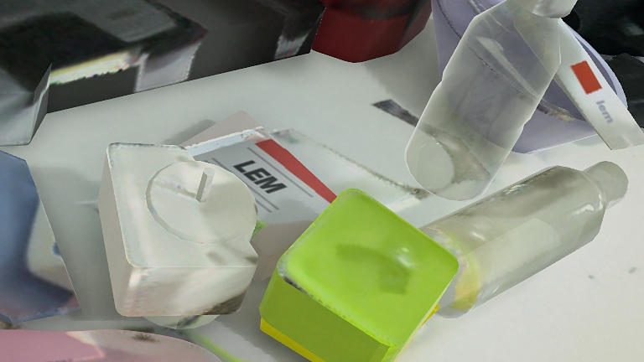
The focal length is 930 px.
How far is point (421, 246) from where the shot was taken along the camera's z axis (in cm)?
35.2

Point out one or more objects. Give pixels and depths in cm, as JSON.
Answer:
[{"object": "clear bottle", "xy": [448, 135], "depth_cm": 40.9}, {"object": "white multi socket plug", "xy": [199, 277], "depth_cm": 31.1}, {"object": "white flat strip", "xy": [596, 111], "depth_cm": 42.7}]

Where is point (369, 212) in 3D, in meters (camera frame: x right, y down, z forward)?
(0.018, 0.012, 0.357)

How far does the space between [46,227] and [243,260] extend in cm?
9.1

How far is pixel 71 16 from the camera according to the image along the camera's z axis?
40.5cm

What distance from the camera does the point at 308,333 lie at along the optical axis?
1.089 ft

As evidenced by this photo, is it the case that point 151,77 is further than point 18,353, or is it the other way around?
point 151,77

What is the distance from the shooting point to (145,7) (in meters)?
0.424

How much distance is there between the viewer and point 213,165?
0.338 meters

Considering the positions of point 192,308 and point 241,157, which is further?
point 241,157

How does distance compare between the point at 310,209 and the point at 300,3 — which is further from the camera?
the point at 300,3

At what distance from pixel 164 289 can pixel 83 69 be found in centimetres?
12.9

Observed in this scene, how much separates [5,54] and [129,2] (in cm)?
6.8

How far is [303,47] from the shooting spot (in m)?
0.479

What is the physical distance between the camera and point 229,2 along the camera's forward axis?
0.445 meters

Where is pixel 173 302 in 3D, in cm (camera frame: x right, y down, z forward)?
(-5.1, 4.2, 31.9)

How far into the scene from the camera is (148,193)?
321mm

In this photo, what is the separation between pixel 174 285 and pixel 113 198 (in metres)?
0.037
